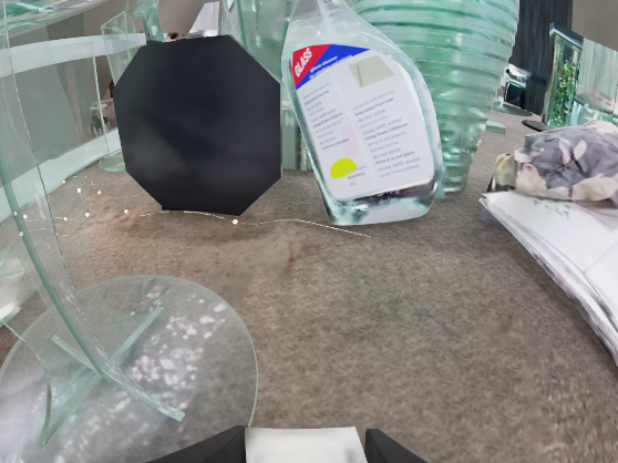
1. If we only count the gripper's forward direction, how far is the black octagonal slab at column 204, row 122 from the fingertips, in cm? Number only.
15.4
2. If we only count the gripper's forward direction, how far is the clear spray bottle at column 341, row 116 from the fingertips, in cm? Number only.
15.6
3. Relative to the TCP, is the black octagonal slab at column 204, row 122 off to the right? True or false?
false
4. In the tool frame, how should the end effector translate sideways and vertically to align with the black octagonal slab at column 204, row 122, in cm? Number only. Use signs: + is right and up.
(-8.6, 12.8)
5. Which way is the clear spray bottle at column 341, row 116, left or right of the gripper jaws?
right
